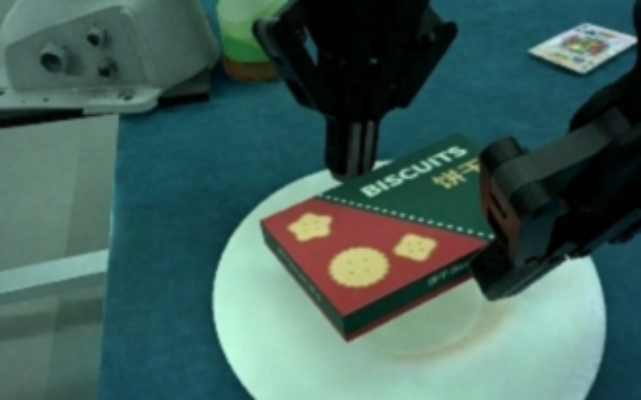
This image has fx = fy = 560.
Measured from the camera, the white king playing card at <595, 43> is 52.8 cm away.
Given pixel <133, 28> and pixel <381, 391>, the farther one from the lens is pixel <133, 28>.
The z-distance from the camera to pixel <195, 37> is 51.2 cm.
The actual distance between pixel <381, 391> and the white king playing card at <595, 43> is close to 40.3 cm.
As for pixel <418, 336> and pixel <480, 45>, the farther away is pixel <480, 45>.
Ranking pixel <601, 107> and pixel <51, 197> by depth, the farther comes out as pixel <51, 197>.
